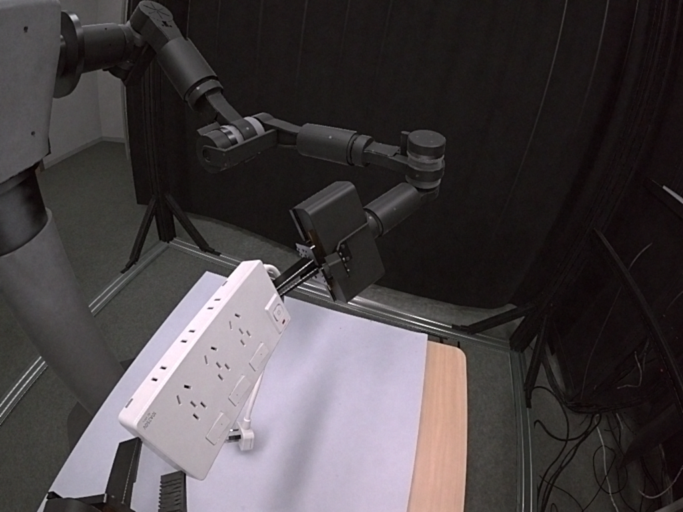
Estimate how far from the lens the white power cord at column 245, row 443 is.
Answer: about 0.367 metres
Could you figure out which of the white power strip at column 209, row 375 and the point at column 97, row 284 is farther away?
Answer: the point at column 97, row 284
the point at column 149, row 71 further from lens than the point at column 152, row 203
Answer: no
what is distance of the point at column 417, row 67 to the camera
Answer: about 1.019 metres
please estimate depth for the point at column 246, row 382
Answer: about 0.277 metres
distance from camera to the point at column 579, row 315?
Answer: about 1.231 metres
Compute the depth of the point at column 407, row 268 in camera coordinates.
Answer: about 1.540 metres
